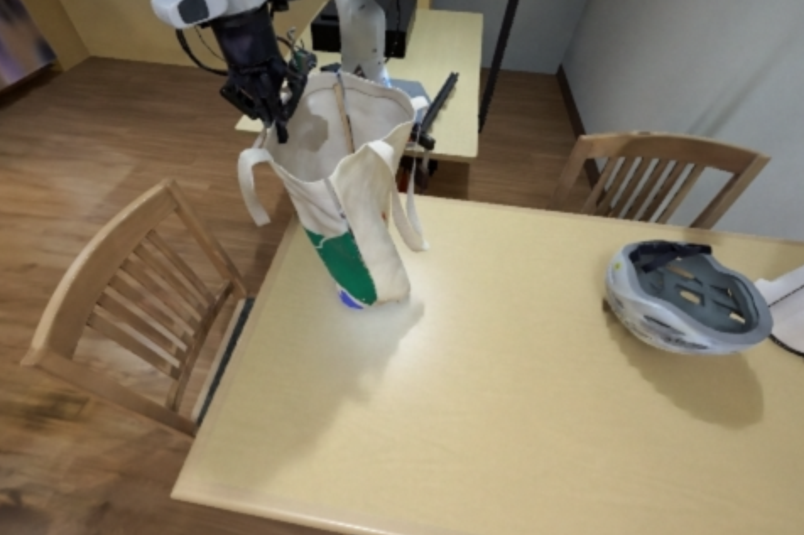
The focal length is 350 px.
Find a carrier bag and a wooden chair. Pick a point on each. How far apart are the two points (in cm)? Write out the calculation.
Carrier bag: at (313, 156), depth ≈ 71.0 cm
Wooden chair: at (117, 242), depth ≈ 70.9 cm
Offset across the image ≈ 43.5 cm
Depth offset = 71.0 - 70.9 = 0.1 cm
Straight-line distance = sqrt(offset across the image^2 + depth offset^2) = sqrt(43.5^2 + 0.1^2) = 43.5 cm
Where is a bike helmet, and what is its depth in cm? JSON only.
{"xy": [668, 329], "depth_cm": 58.8}
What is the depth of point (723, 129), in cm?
128.3
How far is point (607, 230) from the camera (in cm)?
86.7
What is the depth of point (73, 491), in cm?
117.0
